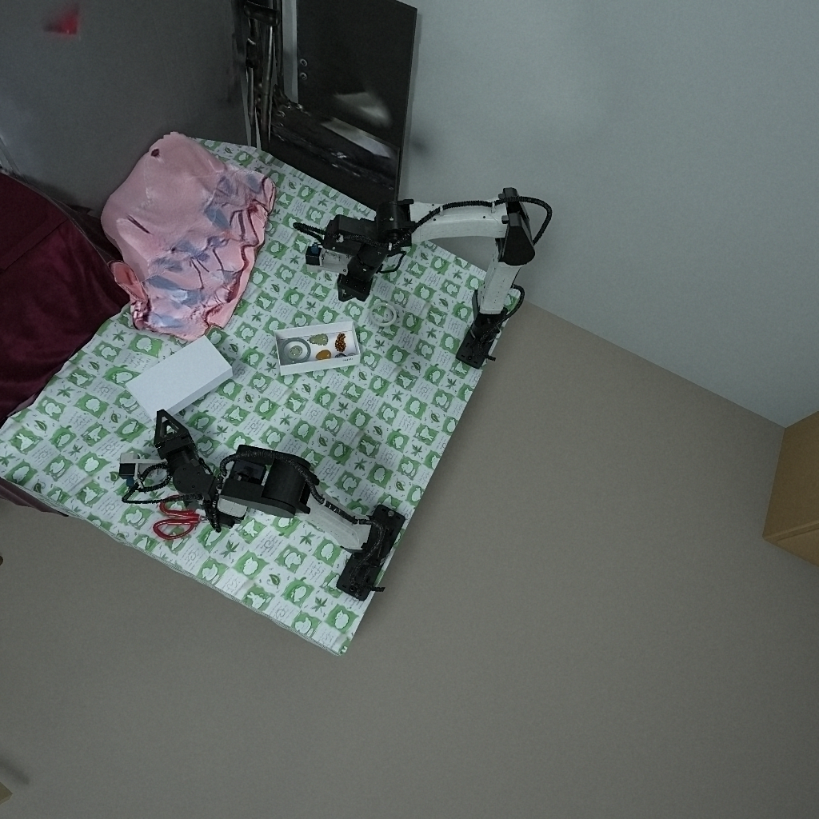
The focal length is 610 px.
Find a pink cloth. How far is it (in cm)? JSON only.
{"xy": [178, 284], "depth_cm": 147.1}
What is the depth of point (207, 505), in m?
1.15
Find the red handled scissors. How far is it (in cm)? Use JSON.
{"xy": [204, 519], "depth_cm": 127.9}
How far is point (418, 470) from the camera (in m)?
1.40
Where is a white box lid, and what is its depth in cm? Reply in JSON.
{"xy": [166, 390], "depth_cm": 124.0}
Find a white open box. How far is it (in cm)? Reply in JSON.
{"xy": [289, 369], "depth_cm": 142.0}
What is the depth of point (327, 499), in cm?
105.8
